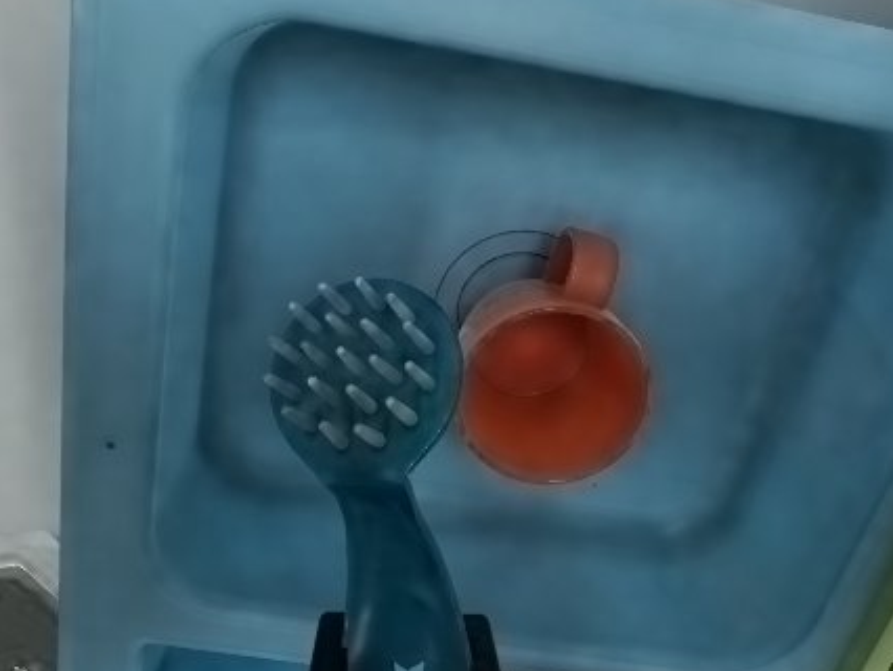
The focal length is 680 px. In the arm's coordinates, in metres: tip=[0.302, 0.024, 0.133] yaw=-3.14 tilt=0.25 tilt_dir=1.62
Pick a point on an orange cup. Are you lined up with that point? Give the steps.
Orange cup: at (583, 395)
Spot straight below the gripper: (400, 410)
Gap right in the picture ≈ 0.062 m
Gap up in the picture ≈ 0.014 m
Picture right, in the arm's axes = (cos(yaw), sin(yaw)) = (cos(-3.14), sin(-3.14)) = (-1.000, -0.002)
Picture up, in the arm's axes = (-sin(yaw), cos(yaw)) = (0.002, -1.000)
Move = gap right * picture right + gap up * picture up = 0.062 * (-1.000, -0.002) + 0.014 * (0.002, -1.000) = (-0.062, -0.014) m
Goal = tip + move = (0.302, 0.024) + (-0.062, -0.014) = (0.240, 0.010) m
Length of the move = sqrt((-0.062)^2 + (-0.014)^2) = 0.064 m
Lined up (within 0.02 m)? 0.064 >= 0.02, so no
